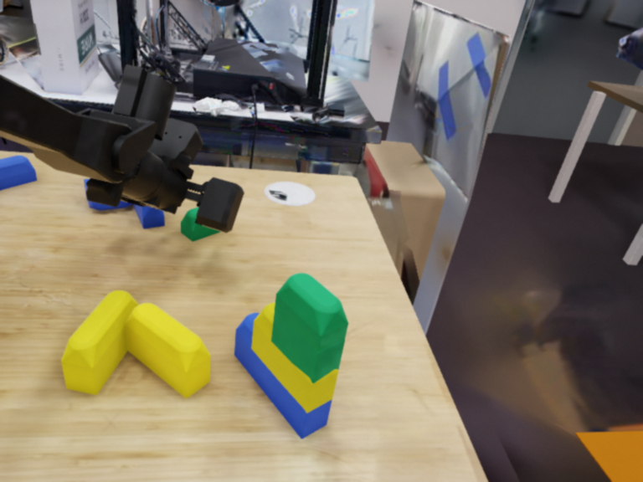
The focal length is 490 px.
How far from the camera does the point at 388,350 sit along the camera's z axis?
59.0 centimetres

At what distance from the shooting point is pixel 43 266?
63.5 centimetres

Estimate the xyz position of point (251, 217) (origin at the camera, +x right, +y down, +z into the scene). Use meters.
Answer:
(-0.115, -0.038, 0.812)

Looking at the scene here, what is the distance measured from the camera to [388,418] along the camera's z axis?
50.5 centimetres

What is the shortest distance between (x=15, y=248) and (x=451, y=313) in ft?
5.146

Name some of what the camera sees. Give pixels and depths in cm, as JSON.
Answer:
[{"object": "blue toy brick", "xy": [300, 422], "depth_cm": 46.4}, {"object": "white box", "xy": [67, 38], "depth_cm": 95.0}, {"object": "green toy brick", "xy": [296, 303], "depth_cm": 42.0}, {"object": "yellow toy brick", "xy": [308, 398], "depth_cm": 44.2}]

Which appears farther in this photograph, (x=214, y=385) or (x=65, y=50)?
(x=65, y=50)

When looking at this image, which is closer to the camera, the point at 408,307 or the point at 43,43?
the point at 408,307

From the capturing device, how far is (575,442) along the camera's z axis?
4.788 ft

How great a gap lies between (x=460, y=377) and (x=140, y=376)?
52.00 inches

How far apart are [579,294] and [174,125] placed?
204.7cm

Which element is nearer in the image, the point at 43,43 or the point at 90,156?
the point at 90,156

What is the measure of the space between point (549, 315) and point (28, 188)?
6.119 ft

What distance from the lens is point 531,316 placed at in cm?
195.7

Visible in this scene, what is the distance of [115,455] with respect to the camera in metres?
0.431

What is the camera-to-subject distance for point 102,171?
44.2 cm

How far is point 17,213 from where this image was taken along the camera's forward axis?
72.9cm

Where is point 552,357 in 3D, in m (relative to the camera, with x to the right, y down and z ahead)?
(0.826, 0.418, 1.765)
